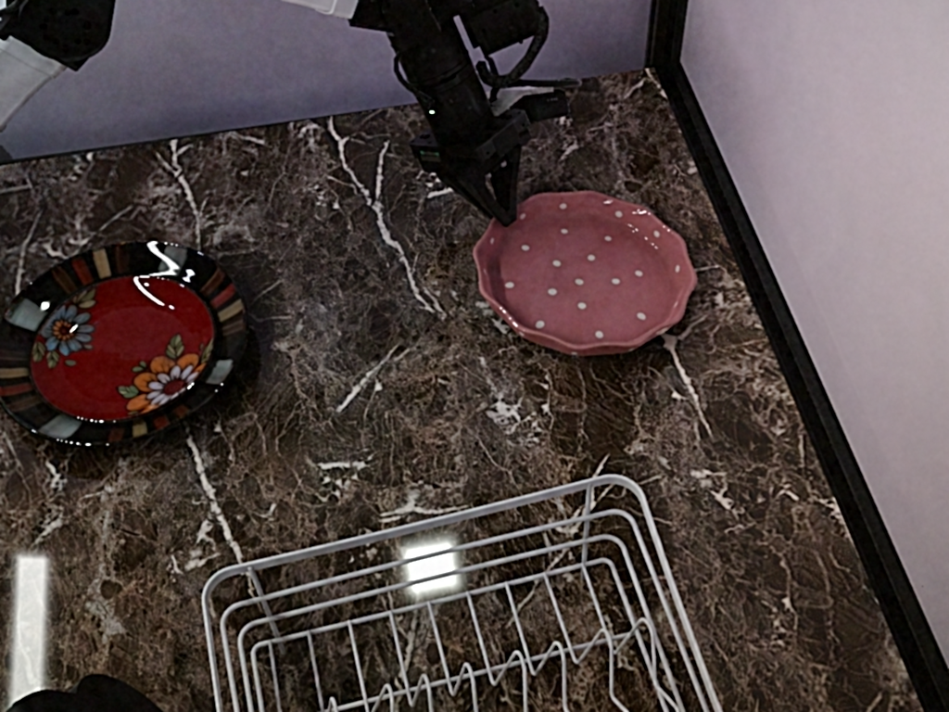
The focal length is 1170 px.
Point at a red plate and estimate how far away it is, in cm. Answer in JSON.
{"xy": [104, 378], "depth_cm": 100.6}
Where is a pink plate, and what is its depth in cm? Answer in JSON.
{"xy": [536, 273], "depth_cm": 105.6}
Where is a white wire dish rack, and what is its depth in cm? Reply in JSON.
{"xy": [281, 557], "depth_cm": 78.8}
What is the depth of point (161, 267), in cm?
107.4
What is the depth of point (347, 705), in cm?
82.0
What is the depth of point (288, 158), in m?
1.182
